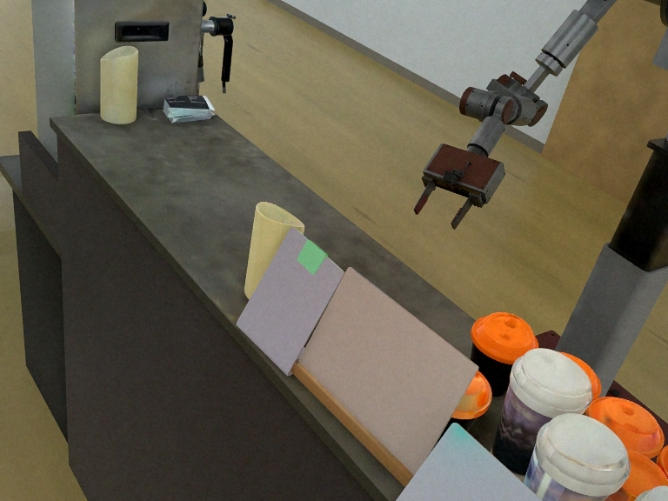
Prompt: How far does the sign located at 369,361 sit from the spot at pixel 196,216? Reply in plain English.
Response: Estimated: 49.5 cm.

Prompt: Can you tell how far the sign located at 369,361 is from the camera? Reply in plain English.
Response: Somewhere near 81.9 cm.

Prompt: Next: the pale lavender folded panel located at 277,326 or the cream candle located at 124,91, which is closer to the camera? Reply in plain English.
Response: It's the pale lavender folded panel.

